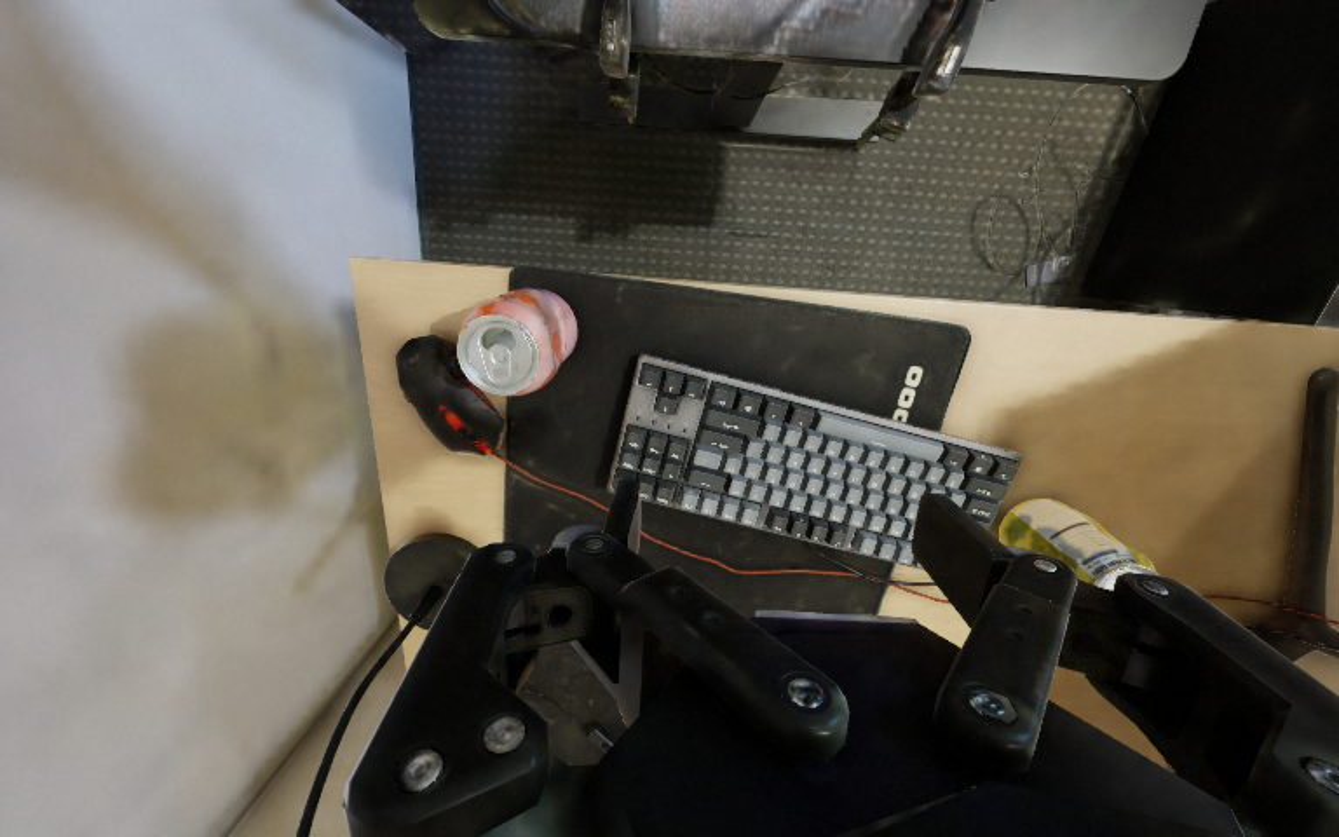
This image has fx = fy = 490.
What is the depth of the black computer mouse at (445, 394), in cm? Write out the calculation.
True size ≈ 12.3 cm
Edges: (410, 340), (485, 456)
Size in the image = √((485 - 410)² + (456 - 340)²) = 138 px
Distance from the camera = focal length · true size / size in the image = 490 · 12.3 / 138 = 43.7 cm
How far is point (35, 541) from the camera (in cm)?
49.1
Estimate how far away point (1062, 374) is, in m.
0.439
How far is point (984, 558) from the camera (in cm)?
12.1
